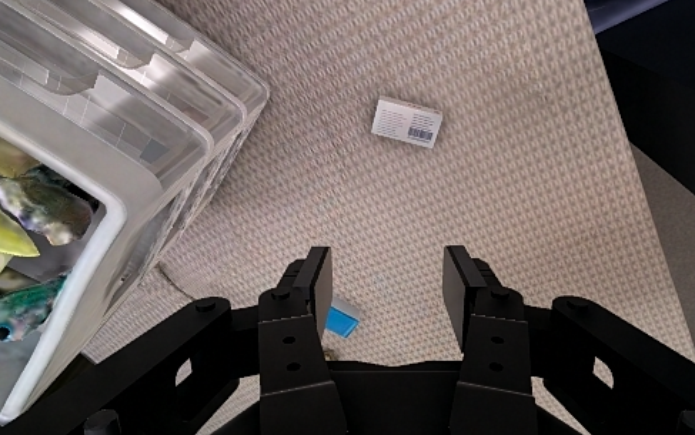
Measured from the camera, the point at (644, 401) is 8.0cm away.
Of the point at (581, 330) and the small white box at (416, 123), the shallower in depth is the point at (581, 330).
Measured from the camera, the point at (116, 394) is 8.1cm away.
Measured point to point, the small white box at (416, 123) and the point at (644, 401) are 29.9cm apart.
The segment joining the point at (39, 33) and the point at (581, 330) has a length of 29.5cm.
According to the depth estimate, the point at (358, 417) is 7.3cm from the camera.
